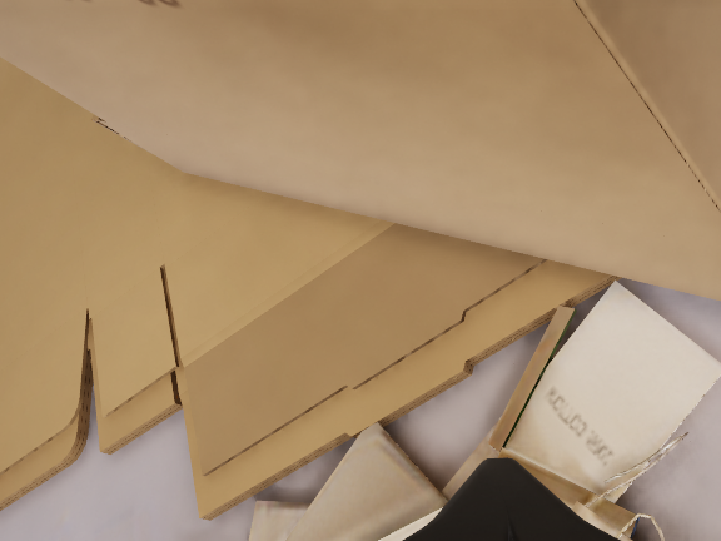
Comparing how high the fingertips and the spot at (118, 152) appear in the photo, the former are lower.
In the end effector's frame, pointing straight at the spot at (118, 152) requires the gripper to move down.
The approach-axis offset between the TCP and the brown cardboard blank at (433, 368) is 19.0 cm.
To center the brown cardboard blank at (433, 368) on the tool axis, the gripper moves 1.7 cm to the left and 7.5 cm down.
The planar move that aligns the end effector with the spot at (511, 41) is 0.3 cm to the right and 5.1 cm up.
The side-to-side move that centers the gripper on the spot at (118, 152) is 18.1 cm to the left.
